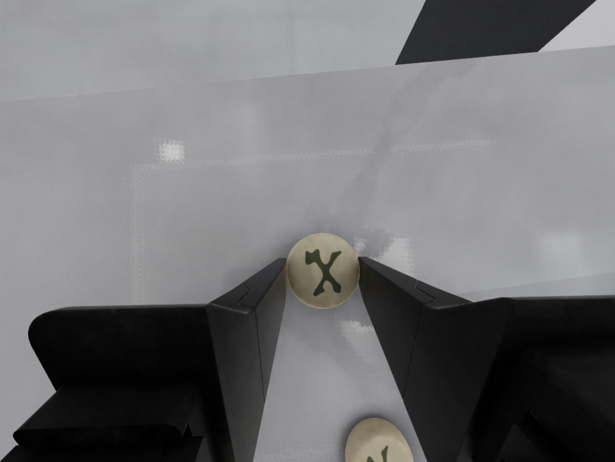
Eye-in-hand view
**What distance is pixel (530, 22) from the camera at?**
Around 23.0 cm.

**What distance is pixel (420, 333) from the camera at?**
Around 6.0 cm.

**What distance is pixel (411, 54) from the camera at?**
Around 31.4 cm.

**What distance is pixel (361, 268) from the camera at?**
Around 10.0 cm.

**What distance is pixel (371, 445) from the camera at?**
Around 11.4 cm.

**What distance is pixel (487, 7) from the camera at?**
Around 23.6 cm.

